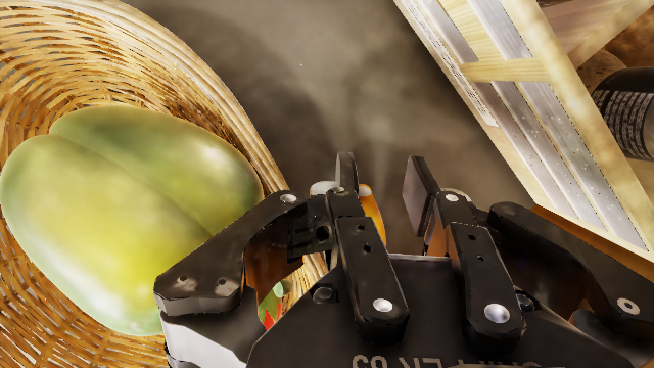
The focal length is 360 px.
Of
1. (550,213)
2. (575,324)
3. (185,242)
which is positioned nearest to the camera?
(575,324)

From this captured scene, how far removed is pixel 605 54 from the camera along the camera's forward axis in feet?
0.589

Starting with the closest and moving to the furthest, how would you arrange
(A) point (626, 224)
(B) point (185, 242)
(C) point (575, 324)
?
(C) point (575, 324) → (B) point (185, 242) → (A) point (626, 224)

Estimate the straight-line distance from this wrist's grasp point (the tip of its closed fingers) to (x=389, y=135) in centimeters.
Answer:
4.2

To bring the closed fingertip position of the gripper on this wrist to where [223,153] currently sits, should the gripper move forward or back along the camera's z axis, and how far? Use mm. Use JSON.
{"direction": "back", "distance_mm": 37}

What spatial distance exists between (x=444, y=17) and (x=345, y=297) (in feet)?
0.403

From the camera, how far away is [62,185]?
11.3 cm

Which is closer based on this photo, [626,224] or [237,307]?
[237,307]

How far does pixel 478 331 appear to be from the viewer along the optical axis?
74mm

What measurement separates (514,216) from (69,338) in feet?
0.728

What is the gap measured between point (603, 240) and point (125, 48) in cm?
24.3

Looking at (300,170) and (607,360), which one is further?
(300,170)

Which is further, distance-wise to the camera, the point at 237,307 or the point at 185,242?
the point at 185,242

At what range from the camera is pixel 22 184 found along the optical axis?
11.3cm

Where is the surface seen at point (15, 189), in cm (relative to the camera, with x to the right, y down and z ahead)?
(-9.9, 0.2, 11.4)

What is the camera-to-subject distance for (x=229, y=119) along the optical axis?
138 millimetres

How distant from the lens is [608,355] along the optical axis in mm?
78

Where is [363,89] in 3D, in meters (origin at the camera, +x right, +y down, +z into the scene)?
(0.020, -0.052, 0.198)

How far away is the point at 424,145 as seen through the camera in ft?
0.694

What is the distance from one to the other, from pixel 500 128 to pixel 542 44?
0.243ft

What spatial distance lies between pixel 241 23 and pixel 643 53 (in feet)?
0.665

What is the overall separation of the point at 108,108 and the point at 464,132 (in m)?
0.181

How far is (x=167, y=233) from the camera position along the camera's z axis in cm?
11.8

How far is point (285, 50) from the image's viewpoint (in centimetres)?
18.8

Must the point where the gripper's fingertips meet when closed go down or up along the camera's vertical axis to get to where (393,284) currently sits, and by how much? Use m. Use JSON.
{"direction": "down", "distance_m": 0.028}

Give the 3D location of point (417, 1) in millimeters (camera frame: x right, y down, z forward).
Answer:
(40, -81, 159)

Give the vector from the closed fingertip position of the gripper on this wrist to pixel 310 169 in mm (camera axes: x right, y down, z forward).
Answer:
(-34, -4, 33)
